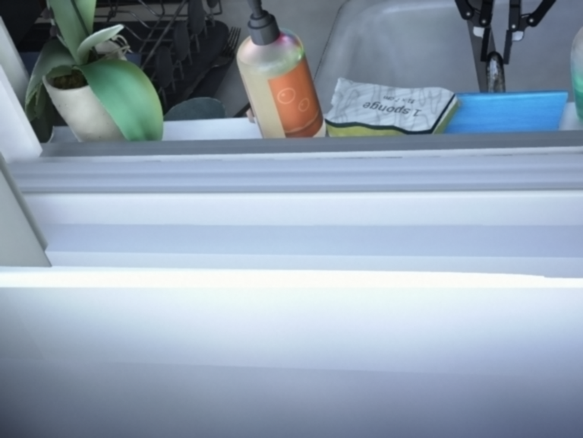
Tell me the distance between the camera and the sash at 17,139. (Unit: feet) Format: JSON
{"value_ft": 4}
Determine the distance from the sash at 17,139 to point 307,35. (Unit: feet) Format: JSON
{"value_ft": 2}
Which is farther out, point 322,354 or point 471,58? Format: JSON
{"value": "point 471,58"}
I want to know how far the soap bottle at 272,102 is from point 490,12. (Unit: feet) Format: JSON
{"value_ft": 1}
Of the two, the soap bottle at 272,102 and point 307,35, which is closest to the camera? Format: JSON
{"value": "soap bottle at 272,102"}
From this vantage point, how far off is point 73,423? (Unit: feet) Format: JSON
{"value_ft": 5}
